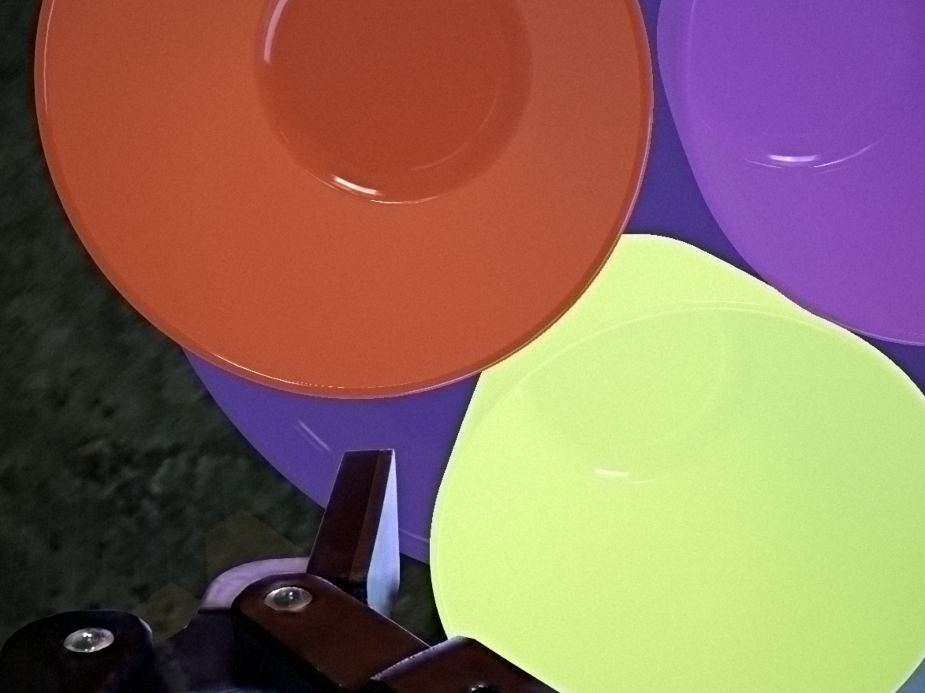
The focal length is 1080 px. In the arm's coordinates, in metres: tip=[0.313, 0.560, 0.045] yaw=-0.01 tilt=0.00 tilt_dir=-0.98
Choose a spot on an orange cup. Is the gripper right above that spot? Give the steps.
Orange cup: at (386, 98)
Going straight down, the gripper lands at: (620, 342)
Gap right in the image: about -0.048 m
Gap up in the image: about 0.052 m
Image right, in the arm's axes = (cos(yaw), sin(yaw)) = (cos(-0.01), sin(-0.01)) = (1.000, -0.010)
Image up, in the arm's axes = (-sin(yaw), cos(yaw)) = (0.010, 1.000)
Move = gap right * image right + gap up * image up = -0.048 * (1.000, -0.010) + 0.052 * (0.010, 1.000) = (-0.047, 0.052) m
Goal = tip + move = (0.313, 0.560) + (-0.047, 0.052) = (0.266, 0.612) m
Distance to move = sqrt((-0.047)^2 + 0.052^2) = 0.070 m
Lined up (within 0.02 m)? 0.070 >= 0.02, so no
